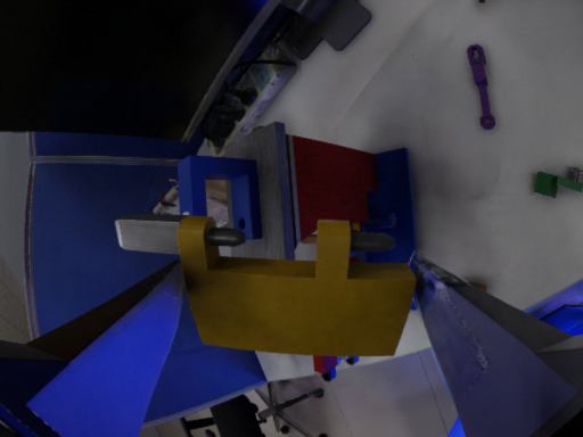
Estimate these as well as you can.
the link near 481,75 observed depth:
9.0 inches.
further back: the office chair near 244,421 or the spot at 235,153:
The office chair near 244,421.
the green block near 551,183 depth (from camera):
7.3 inches.
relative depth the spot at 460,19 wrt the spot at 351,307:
6.1 inches.
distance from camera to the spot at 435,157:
11.7 inches.
